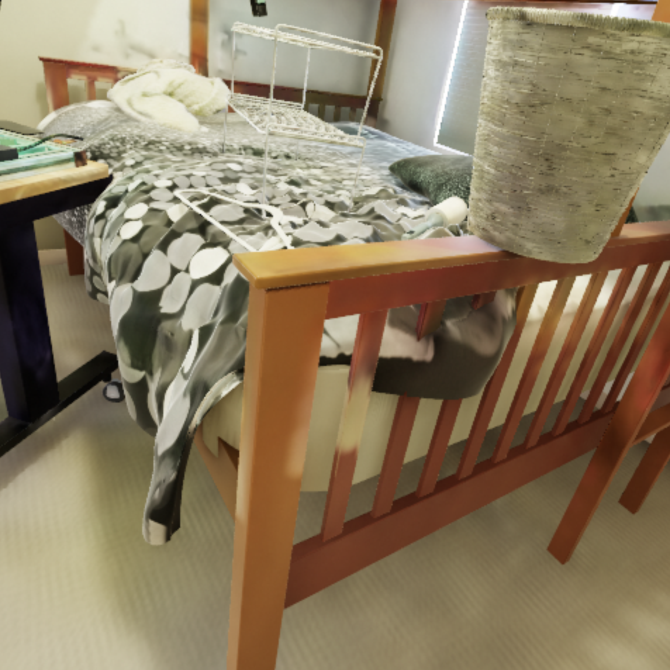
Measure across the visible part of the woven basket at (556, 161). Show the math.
Actual size ≈ 28.2 cm
Edges: (584, 263), (607, 15)
Size in pixels = √((607 - 584)² + (263 - 15)²) = 249 px
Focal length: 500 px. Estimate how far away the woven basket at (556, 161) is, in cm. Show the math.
Depth = focal length · actual size / size in pixels = 500 · 28.2 / 249 = 56.6 cm
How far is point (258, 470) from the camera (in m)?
0.600
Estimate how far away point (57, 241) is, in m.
2.364
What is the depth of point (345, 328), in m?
0.673
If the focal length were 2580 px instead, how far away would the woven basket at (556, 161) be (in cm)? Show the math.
Depth = focal length · actual size / size in pixels = 2580 · 28.2 / 249 = 292.2 cm
